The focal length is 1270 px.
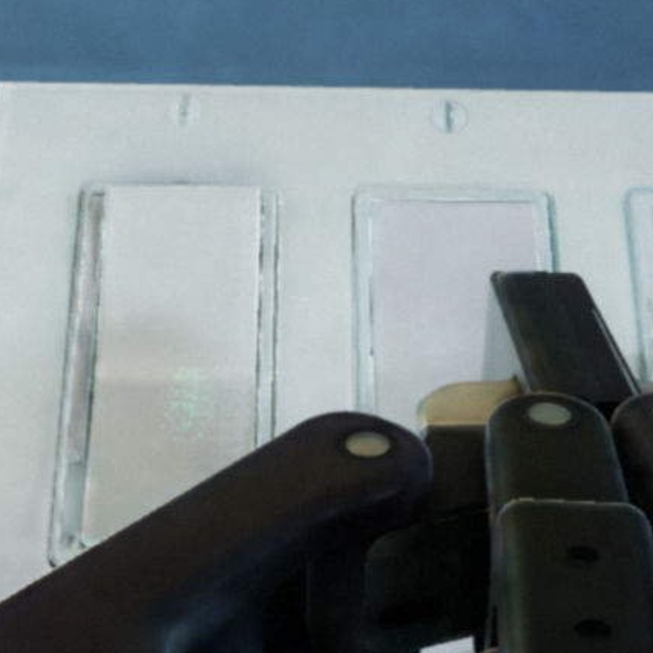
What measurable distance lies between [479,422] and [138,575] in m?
0.05

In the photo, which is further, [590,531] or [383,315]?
[383,315]

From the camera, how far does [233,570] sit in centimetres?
10.1

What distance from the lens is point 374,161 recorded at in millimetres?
220

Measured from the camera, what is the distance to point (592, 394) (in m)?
0.13

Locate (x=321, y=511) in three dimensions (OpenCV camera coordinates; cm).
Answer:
(0.0, 1.6, 10.9)

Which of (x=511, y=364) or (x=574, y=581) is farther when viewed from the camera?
(x=511, y=364)

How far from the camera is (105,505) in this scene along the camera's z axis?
7.45 inches

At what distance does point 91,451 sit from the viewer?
193mm

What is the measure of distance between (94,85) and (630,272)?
9.8 centimetres

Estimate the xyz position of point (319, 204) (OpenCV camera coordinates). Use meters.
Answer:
(-0.001, -0.020, 0.216)

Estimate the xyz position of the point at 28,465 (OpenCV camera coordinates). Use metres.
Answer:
(-0.046, 0.021, 0.194)

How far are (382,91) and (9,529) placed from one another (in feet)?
0.33

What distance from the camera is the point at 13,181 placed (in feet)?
0.71

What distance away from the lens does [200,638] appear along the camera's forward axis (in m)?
0.10

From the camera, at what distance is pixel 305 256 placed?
0.693 ft

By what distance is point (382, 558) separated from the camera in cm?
11.6

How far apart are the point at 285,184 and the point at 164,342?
0.04 meters

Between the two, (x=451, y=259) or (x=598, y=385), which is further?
(x=451, y=259)

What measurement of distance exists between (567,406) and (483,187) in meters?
0.10

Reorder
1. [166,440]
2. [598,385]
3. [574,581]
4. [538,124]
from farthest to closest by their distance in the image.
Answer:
[538,124], [166,440], [598,385], [574,581]

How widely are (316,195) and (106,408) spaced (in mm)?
52

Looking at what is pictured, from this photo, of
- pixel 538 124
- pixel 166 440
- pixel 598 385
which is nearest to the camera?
pixel 598 385
